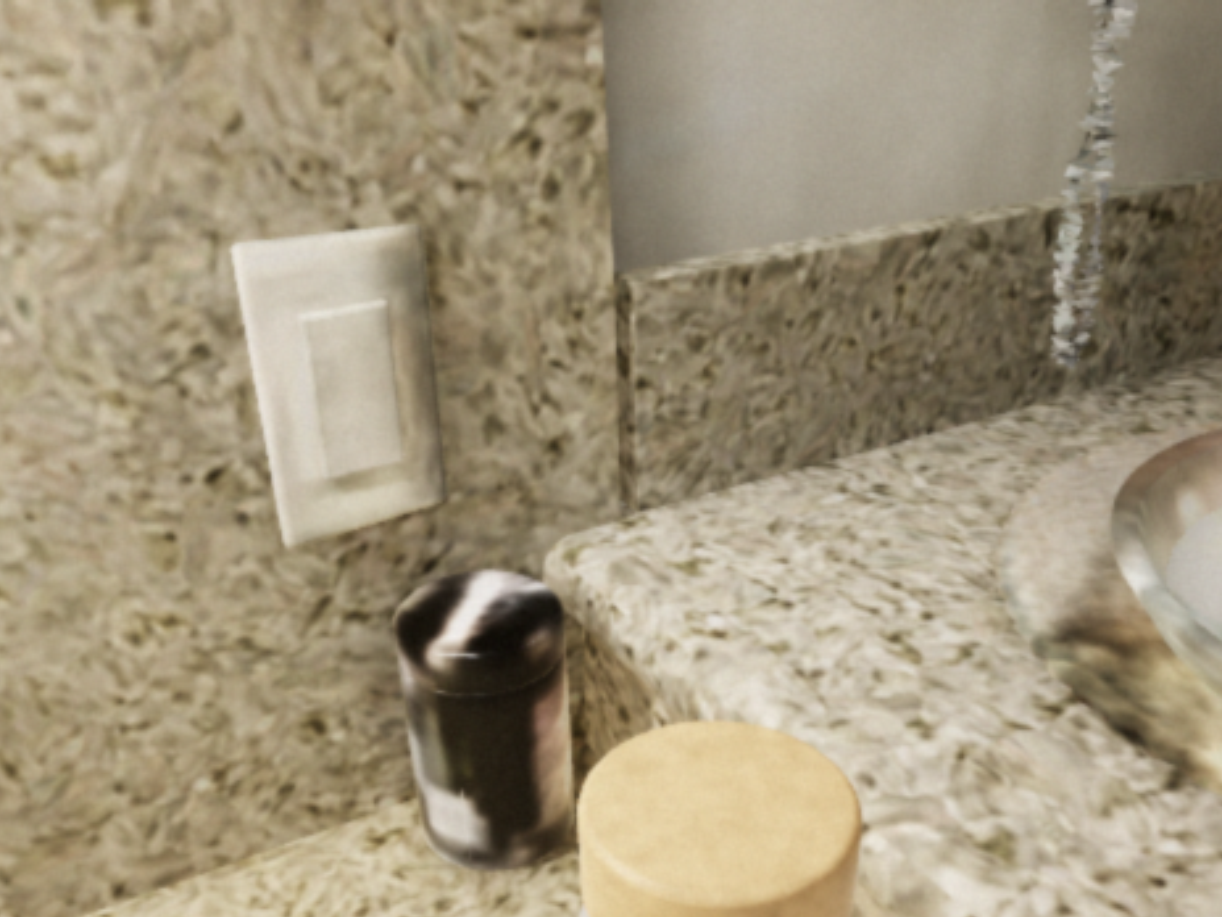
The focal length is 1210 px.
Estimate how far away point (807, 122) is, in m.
0.54
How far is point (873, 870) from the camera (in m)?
0.38
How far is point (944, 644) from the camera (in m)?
0.46
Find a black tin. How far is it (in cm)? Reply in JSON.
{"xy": [464, 628], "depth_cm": 48.6}
